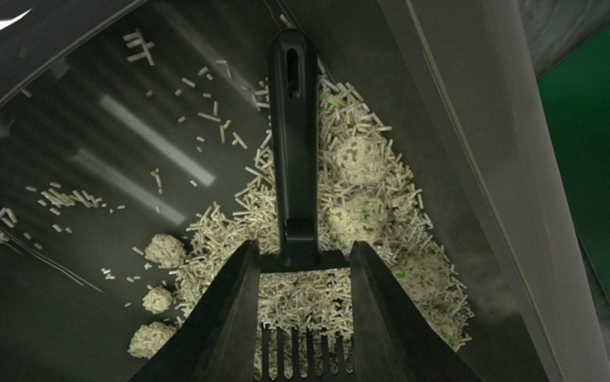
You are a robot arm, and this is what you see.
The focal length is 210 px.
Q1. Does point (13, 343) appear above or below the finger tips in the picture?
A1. Point (13, 343) appears below the finger tips in the picture.

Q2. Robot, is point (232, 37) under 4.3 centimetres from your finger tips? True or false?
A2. false

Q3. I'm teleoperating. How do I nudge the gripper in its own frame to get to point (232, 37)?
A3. In the end effector's own frame, reaching point (232, 37) takes a move of 3.3 centimetres to the left, 8.7 centimetres up and 5.0 centimetres forward.

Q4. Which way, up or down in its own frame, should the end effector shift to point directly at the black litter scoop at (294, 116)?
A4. For pointing at the black litter scoop at (294, 116), the required vertical shift in the gripper's frame is up.

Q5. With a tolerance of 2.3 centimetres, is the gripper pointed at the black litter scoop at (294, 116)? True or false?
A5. false

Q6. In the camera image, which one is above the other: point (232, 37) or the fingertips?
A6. In the camera image, point (232, 37) is above the fingertips.

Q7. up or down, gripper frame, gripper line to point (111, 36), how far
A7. In the wrist camera image, the vertical offset of point (111, 36) from the gripper's pointing line is 8.7 centimetres up.

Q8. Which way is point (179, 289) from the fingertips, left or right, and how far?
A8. The arm's lateral step to align the jaws with point (179, 289) is 9.4 centimetres to the left.

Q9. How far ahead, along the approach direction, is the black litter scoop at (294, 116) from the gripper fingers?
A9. The forward offset of the black litter scoop at (294, 116) from the gripper's fingertips along the approach axis is 3.3 centimetres.

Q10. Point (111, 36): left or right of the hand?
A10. With respect to the fingers, point (111, 36) is located on the left.

